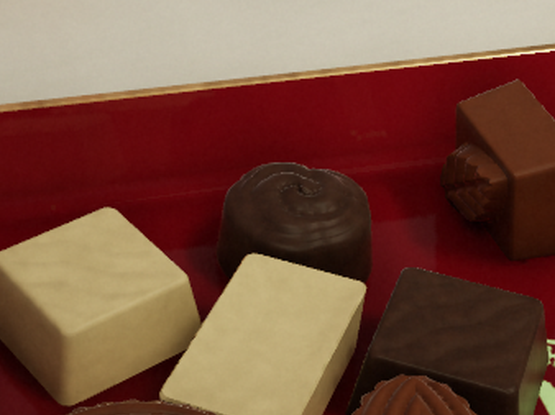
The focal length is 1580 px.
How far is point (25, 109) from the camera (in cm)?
28.5
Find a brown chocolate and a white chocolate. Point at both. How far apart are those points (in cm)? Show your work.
Brown chocolate: pixel (531, 168), depth ≈ 27.3 cm
White chocolate: pixel (245, 376), depth ≈ 24.0 cm
Offset across the image ≈ 5.8 cm
Depth offset = 27.3 − 24.0 = 3.3 cm
Distance = √(offset across the image² + depth offset²) = √(5.8² + 3.3²) = 6.7 cm
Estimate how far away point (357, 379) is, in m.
0.249
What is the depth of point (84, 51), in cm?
34.3
